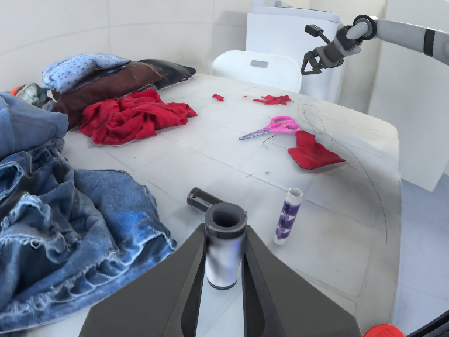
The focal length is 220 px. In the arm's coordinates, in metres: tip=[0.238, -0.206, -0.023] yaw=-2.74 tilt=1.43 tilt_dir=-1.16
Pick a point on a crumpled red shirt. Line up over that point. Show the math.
Crumpled red shirt: at (142, 109)
Spot straight below the gripper: (222, 286)
Offset right in the picture ≈ -0.153 m
Offset up in the picture ≈ 0.276 m
Picture right, in the arm's axes = (cos(yaw), sin(yaw)) = (cos(-2.74), sin(-2.74)) = (-0.920, -0.391)
Picture up, in the arm's axes = (-sin(yaw), cos(yaw)) = (0.391, -0.920)
Move = offset right × picture right + offset up × picture up = -0.153 × (-0.920, -0.391) + 0.276 × (0.391, -0.920) = (0.249, -0.194) m
Target = tip + move = (0.238, -0.206) + (0.249, -0.194) = (0.487, -0.400) m
Length of the move = √(0.249² + (-0.194)²) = 0.316 m
Lined up to begin with (within 0.02 m)? 0.316 ≥ 0.02, so no
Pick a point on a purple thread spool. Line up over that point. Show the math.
Purple thread spool: at (294, 203)
Spot straight below the gripper: (222, 286)
Offset right in the picture ≈ 0.049 m
Offset up in the picture ≈ 0.042 m
Picture right, in the arm's axes = (cos(yaw), sin(yaw)) = (cos(-2.74), sin(-2.74)) = (-0.920, -0.391)
Picture up, in the arm's axes = (-sin(yaw), cos(yaw)) = (0.391, -0.920)
Move = offset right × picture right + offset up × picture up = 0.049 × (-0.920, -0.391) + 0.042 × (0.391, -0.920) = (-0.029, -0.058) m
Target = tip + move = (0.238, -0.206) + (-0.029, -0.058) = (0.209, -0.264) m
Length of the move = √((-0.029)² + (-0.058)²) = 0.065 m
Lined up to begin with (within 0.02 m)? 0.065 ≥ 0.02, so no
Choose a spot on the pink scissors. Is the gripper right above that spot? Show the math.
Pink scissors: at (286, 123)
Spot straight below the gripper: (222, 286)
Offset right in the picture ≈ 0.102 m
Offset up in the picture ≈ 0.294 m
Picture right, in the arm's axes = (cos(yaw), sin(yaw)) = (cos(-2.74), sin(-2.74)) = (-0.920, -0.391)
Picture up, in the arm's axes = (-sin(yaw), cos(yaw)) = (0.391, -0.920)
Move = offset right × picture right + offset up × picture up = 0.102 × (-0.920, -0.391) + 0.294 × (0.391, -0.920) = (0.021, -0.310) m
Target = tip + move = (0.238, -0.206) + (0.021, -0.310) = (0.259, -0.516) m
Length of the move = √(0.021² + (-0.310)²) = 0.311 m
Lined up (within 0.02 m)? 0.311 ≥ 0.02, so no
